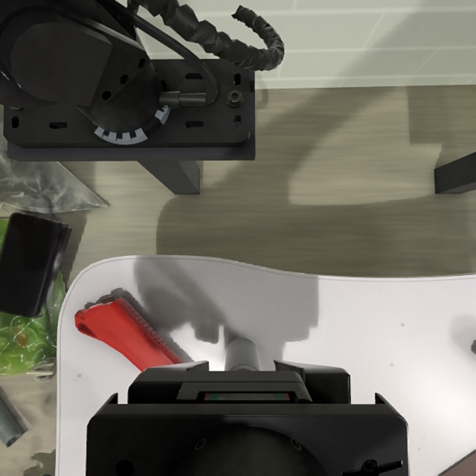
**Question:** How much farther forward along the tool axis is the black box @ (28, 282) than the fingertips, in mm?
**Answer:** Something like 216mm.

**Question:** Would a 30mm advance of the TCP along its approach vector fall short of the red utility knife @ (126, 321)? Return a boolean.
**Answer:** false

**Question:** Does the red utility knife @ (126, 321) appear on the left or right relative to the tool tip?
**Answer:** I'd say left.

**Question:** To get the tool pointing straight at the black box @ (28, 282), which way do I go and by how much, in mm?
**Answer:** You'd go 325mm left and 32mm up.

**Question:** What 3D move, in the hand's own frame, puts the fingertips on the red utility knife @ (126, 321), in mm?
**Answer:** Move 88mm left, 28mm up and 16mm forward.

